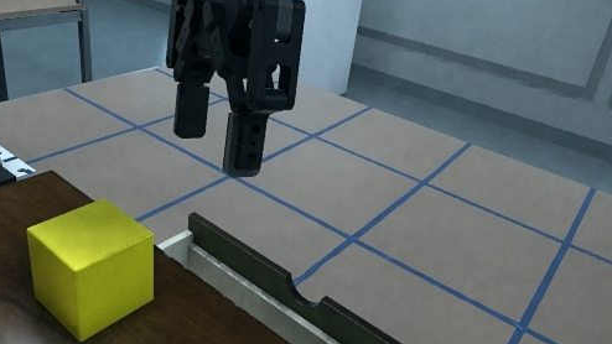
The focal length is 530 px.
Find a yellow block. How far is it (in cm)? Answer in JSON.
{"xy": [84, 287], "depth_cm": 27.6}
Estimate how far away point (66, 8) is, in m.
1.749
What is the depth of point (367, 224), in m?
0.801
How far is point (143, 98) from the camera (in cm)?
113.5
